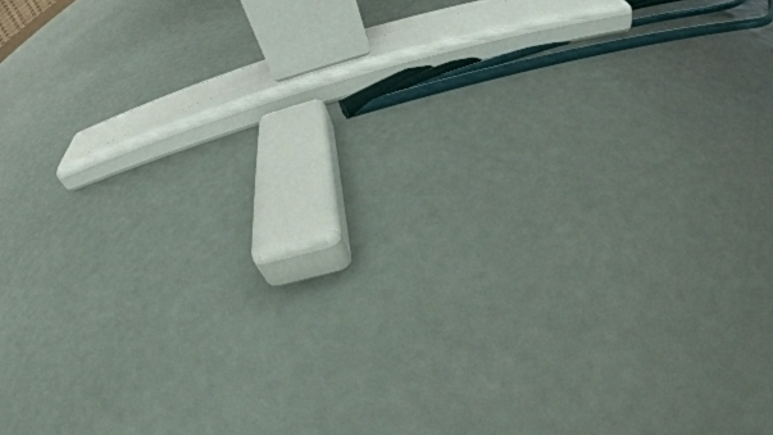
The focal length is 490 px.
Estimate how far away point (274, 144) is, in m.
0.313
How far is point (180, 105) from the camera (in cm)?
40.2
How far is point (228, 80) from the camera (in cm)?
40.7
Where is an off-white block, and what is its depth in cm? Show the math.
Position in the image: (286, 185)
Opposite edges: (254, 199), (342, 187)
Apparent size = √((342 - 254)² + (199 - 187)²) = 89 px
True size ≈ 5.3 cm
Depth = focal length × true size / apparent size = 490 × 5.3 / 89 = 29.2 cm
